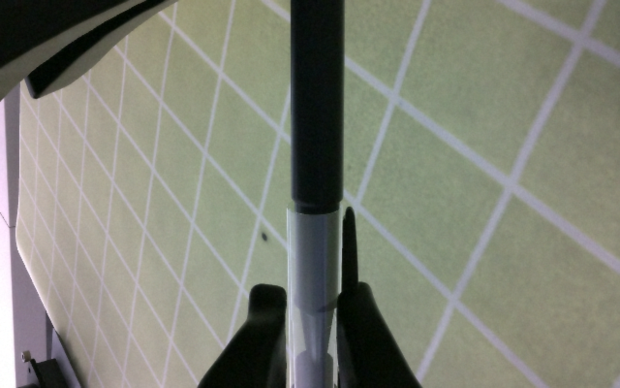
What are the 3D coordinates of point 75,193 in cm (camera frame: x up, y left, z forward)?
(0.0, 15.9, 46.3)

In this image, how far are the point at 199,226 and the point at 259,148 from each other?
7.0 cm

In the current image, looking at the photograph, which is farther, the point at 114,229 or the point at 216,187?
the point at 114,229

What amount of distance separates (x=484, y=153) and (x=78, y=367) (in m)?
0.42

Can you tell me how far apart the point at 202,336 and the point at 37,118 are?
0.27 meters

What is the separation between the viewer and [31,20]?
3.80 inches

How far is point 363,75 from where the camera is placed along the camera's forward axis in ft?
0.69

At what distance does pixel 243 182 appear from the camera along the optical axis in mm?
279

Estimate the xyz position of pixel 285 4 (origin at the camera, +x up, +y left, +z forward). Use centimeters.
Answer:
(6.6, 0.9, 23.8)

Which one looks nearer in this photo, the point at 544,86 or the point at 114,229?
the point at 544,86

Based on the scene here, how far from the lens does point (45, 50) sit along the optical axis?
0.10 m

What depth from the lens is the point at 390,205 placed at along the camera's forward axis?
21.0 cm

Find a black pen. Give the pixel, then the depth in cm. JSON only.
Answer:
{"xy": [321, 66], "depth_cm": 11.1}

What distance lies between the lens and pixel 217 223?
30.3cm

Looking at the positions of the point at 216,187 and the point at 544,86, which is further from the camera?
the point at 216,187

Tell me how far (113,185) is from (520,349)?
0.29 meters

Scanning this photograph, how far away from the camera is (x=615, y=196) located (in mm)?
150

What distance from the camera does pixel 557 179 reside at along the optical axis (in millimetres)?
161
